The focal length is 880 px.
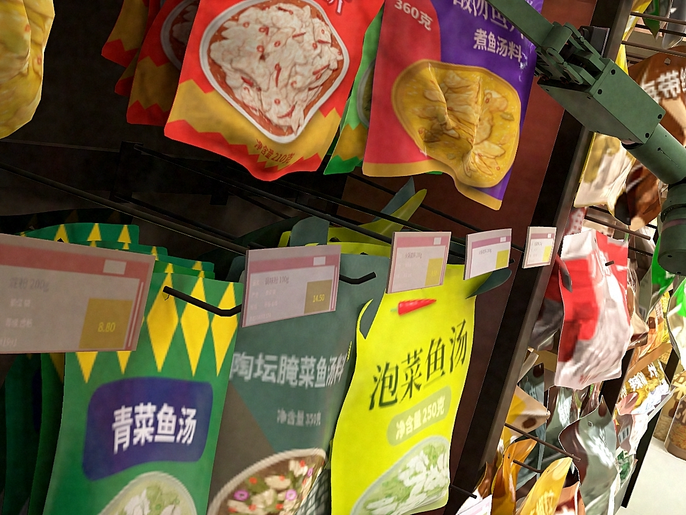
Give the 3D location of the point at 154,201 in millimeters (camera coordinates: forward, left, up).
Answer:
(892, 191, 57)

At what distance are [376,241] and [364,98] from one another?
0.16 m

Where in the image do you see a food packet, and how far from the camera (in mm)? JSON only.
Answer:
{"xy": [498, 274], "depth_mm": 915}

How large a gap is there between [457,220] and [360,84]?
0.808 feet

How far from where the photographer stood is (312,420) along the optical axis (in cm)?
74.6

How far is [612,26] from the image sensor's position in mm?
1009

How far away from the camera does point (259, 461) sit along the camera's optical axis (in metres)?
0.73

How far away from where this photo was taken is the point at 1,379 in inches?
19.37

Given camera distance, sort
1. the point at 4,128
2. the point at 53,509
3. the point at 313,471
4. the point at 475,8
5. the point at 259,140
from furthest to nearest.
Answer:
the point at 475,8 → the point at 313,471 → the point at 259,140 → the point at 53,509 → the point at 4,128

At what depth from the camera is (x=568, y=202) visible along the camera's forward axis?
41.93 inches

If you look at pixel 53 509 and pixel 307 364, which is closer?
pixel 53 509

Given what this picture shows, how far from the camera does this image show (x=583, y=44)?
84.9 cm

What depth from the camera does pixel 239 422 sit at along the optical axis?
71.2 centimetres

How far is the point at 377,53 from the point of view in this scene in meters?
0.80

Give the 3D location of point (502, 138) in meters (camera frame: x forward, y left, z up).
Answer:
(0.871, -0.158, 0.117)

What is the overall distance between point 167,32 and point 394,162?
0.775ft

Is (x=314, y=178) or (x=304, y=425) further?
(x=314, y=178)

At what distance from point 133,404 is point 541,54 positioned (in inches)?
20.72
